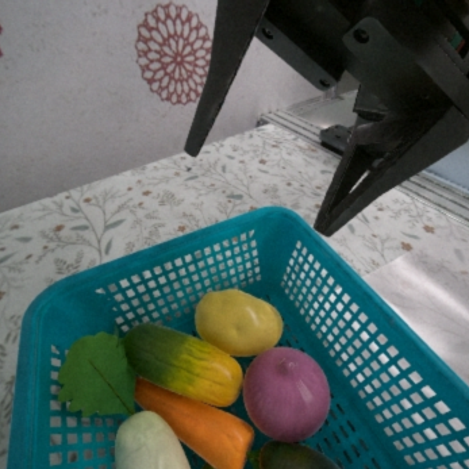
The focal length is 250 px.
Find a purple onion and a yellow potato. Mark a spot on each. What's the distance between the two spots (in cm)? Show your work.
Purple onion: at (283, 411), depth ~ 19.3 cm
Yellow potato: at (252, 335), depth ~ 24.0 cm
Offset in the image plane ~ 4.7 cm
Depth offset = 24.0 - 19.3 = 4.7 cm
Distance = sqrt(offset in the image plane**2 + depth offset**2) = sqrt(4.7**2 + 4.7**2) = 6.6 cm
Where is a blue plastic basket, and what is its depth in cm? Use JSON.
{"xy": [60, 326], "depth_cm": 21.3}
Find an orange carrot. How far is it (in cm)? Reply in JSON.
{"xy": [206, 423], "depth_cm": 20.5}
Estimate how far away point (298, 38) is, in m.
0.126
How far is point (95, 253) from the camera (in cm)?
37.9
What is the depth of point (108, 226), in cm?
41.8
